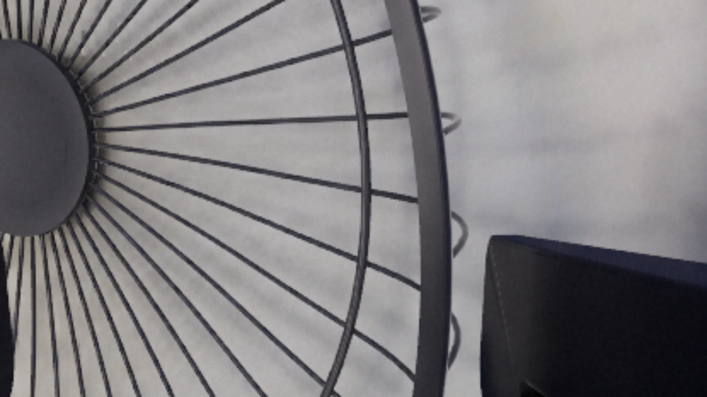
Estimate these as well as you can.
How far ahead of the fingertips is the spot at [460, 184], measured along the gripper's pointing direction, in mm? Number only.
121
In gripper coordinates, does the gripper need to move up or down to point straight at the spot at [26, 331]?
down
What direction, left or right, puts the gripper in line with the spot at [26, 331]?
left
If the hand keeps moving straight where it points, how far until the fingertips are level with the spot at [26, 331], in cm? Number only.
17.2
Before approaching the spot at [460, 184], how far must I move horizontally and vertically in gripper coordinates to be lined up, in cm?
right: 3.9, then down: 3.7
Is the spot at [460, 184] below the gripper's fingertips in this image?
no
